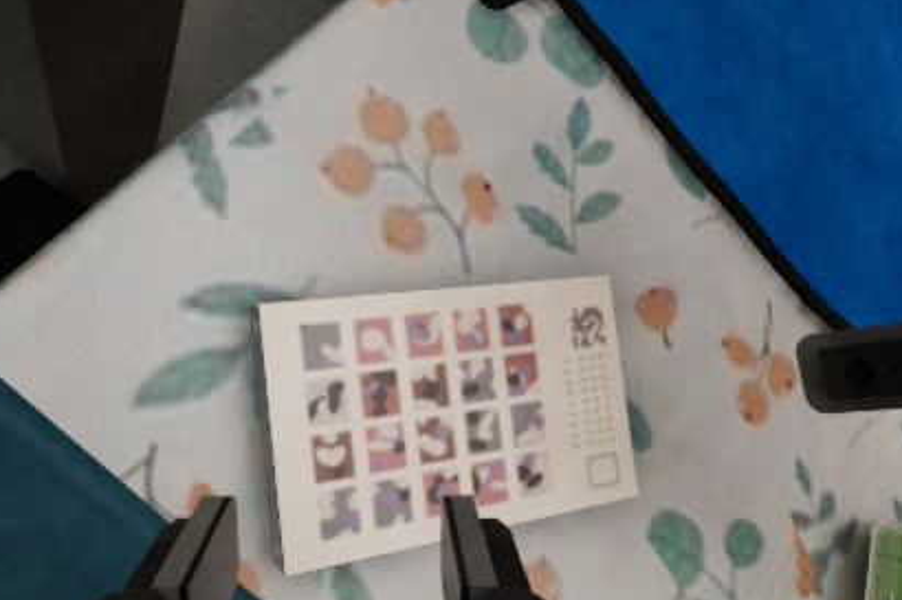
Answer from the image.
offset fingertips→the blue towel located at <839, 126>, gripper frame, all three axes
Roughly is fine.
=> Right 25 centimetres, up 10 centimetres, forward 25 centimetres.
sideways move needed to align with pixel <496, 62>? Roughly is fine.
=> Right 6 centimetres.
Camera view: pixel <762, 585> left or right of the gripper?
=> Right.
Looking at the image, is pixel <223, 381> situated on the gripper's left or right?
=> Left.
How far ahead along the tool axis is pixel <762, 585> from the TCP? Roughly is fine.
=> 16 centimetres.
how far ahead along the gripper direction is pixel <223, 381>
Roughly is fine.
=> 10 centimetres.
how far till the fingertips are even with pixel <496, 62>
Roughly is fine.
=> 19 centimetres.
